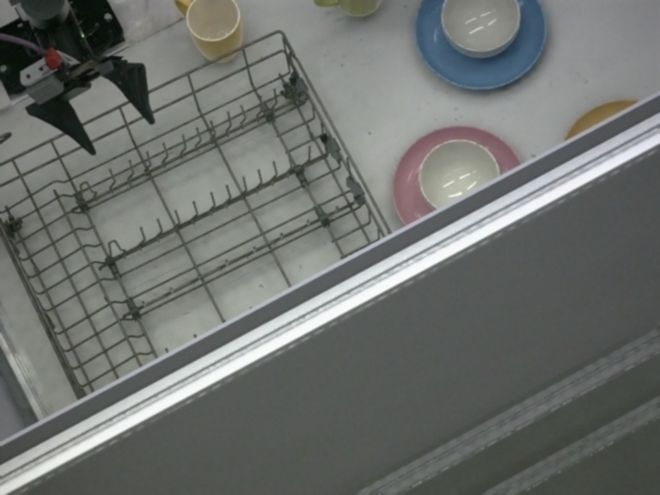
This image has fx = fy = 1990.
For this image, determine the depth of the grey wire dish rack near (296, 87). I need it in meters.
Approx. 2.91 metres
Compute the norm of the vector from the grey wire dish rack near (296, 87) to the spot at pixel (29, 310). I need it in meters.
Approx. 0.51 metres
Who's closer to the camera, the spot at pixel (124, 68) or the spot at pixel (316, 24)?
The spot at pixel (124, 68)
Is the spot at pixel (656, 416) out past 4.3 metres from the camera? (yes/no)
No
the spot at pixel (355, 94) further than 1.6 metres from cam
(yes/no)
Yes
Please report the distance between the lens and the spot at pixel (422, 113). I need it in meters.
Approx. 2.97 metres
